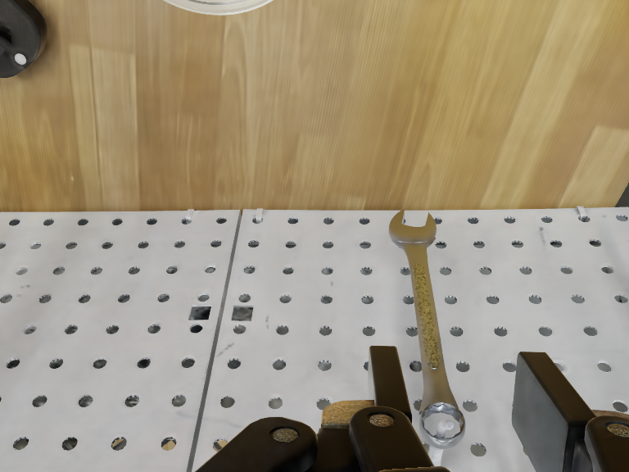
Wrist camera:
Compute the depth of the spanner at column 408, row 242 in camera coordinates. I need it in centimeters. 36.8 centimeters.
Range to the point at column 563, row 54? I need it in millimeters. Roughly 377 millimeters from the viewpoint.
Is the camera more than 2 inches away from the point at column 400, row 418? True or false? true
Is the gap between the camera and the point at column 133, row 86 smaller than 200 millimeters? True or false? false
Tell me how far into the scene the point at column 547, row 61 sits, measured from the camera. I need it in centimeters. It's about 38.0 centimeters away.
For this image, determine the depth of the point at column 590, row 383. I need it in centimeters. Estimated at 33.2 centimeters.
